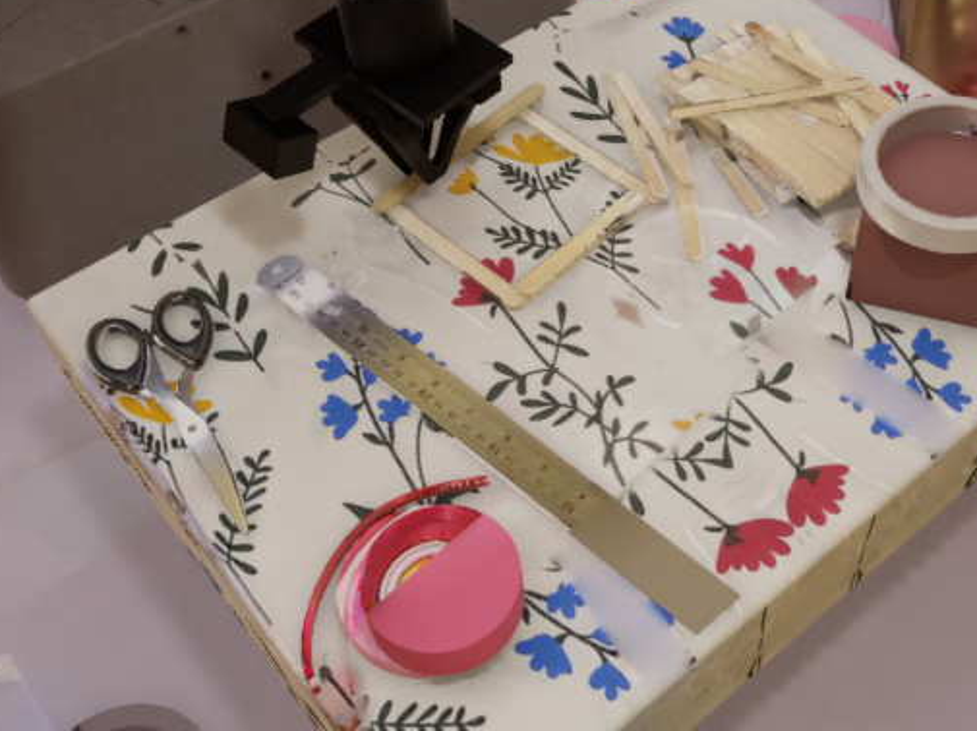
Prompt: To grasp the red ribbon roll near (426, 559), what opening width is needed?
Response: 70 millimeters

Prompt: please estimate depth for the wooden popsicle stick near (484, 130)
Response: 813 millimeters

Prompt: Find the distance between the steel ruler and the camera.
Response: 649 millimeters

